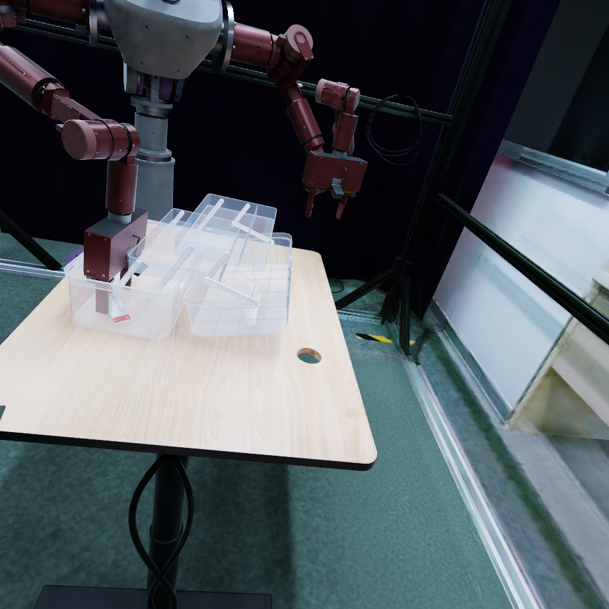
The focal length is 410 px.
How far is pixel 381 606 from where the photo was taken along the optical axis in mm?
1002

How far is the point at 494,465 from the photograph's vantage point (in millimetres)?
1496

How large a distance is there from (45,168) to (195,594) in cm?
208.2

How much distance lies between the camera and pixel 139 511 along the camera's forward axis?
1.07 meters

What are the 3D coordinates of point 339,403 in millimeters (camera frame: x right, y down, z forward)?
(59, 169, 701)

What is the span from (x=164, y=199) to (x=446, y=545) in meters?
1.40

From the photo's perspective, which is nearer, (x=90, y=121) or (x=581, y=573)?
(x=90, y=121)

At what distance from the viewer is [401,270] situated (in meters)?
2.06

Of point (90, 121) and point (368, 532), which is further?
point (368, 532)

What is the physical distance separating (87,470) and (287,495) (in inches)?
22.56

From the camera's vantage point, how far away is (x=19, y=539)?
95.5cm

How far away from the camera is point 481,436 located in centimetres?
161.6

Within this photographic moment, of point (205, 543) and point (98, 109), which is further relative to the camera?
point (98, 109)

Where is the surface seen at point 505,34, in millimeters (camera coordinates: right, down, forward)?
(790, -1062, 1648)

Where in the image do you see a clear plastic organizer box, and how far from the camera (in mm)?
[219,244], 743 mm

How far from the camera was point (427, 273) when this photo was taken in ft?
6.91

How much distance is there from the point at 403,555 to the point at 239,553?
448 mm

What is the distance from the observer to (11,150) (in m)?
2.04
